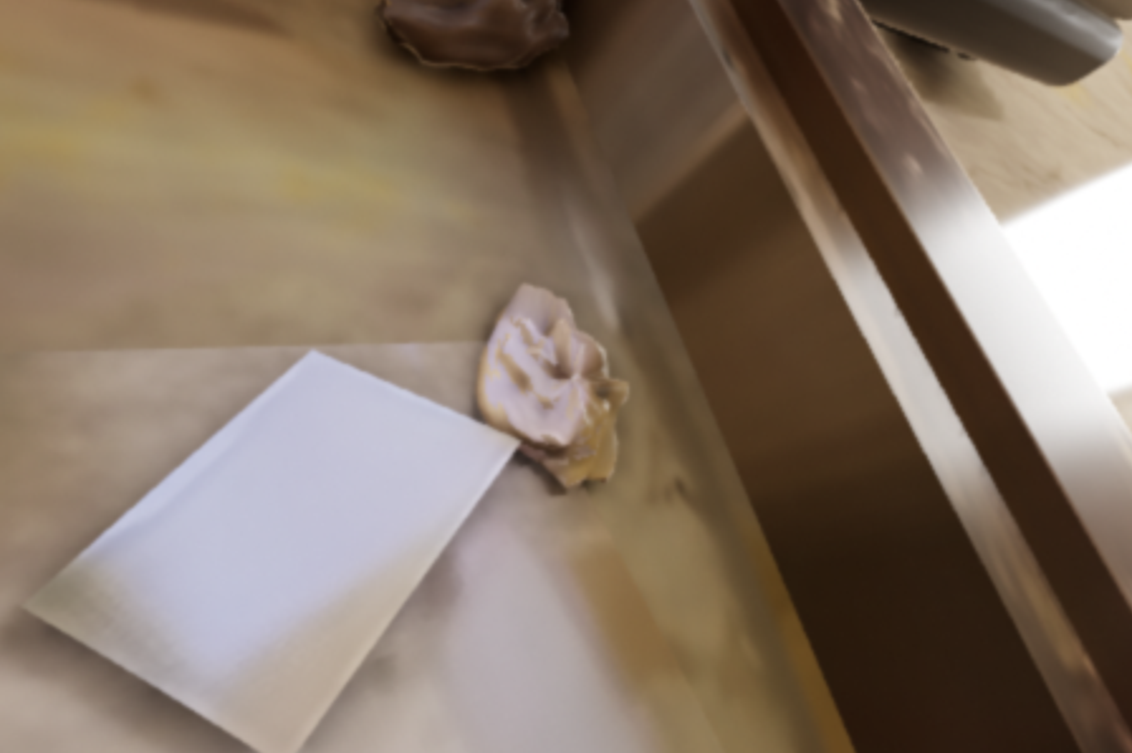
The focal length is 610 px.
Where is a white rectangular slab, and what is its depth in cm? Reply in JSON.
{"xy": [168, 600], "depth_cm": 11.9}
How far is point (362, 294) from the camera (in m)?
0.195
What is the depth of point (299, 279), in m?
0.186
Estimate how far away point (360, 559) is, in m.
0.139
